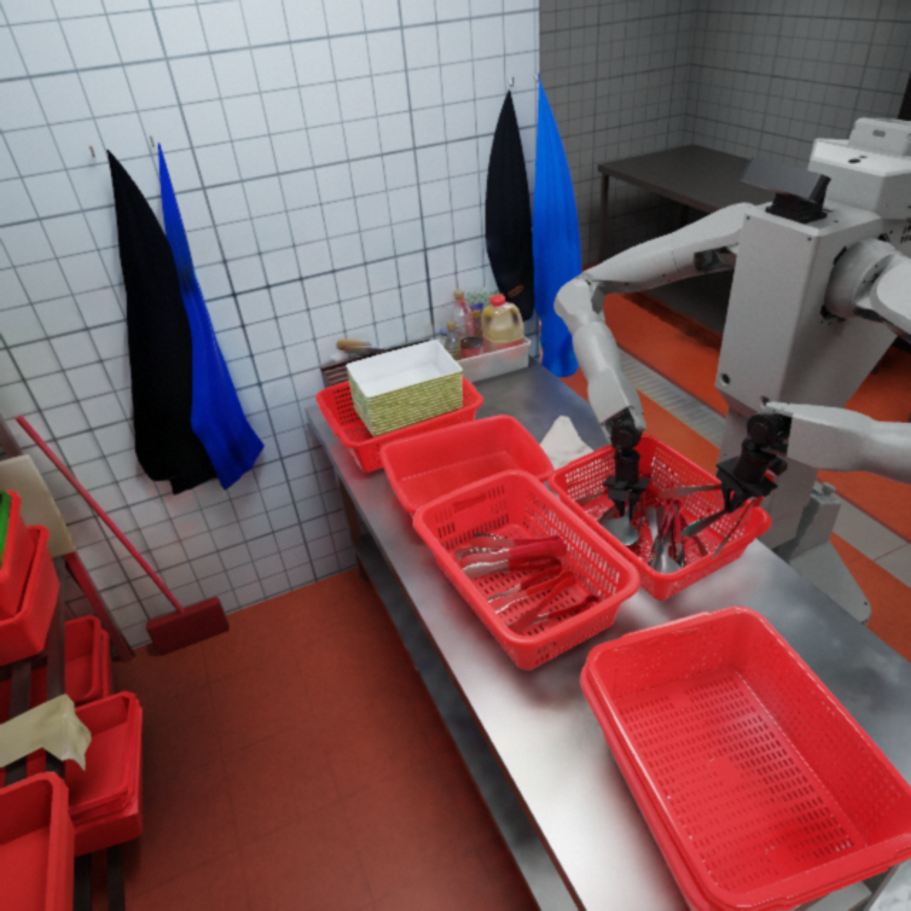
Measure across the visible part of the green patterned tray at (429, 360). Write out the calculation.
Physical size ≈ 29.1 cm
Opposite edges: (356, 382), (449, 355)
Size in the image = √((449 - 356)² + (382 - 355)²) = 97 px
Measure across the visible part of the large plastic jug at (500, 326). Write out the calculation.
Physical size ≈ 14.6 cm
Opposite edges: (497, 306), (505, 348)
Size in the image = √((505 - 497)² + (348 - 306)²) = 43 px
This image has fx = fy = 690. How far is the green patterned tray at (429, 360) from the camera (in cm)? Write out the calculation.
Distance from the camera = focal length · physical size / size in the image = 690 · 29.1 / 97 = 207.0 cm
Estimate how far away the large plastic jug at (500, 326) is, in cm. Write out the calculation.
Distance from the camera = focal length · physical size / size in the image = 690 · 14.6 / 43 = 234.3 cm
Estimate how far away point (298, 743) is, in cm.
218.2
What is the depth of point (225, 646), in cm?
251.3
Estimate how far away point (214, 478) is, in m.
2.304
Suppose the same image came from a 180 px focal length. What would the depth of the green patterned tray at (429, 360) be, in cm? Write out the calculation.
Distance from the camera = focal length · physical size / size in the image = 180 · 29.1 / 97 = 54.0 cm
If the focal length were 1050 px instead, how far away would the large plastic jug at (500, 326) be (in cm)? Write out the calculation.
Distance from the camera = focal length · physical size / size in the image = 1050 · 14.6 / 43 = 356.5 cm
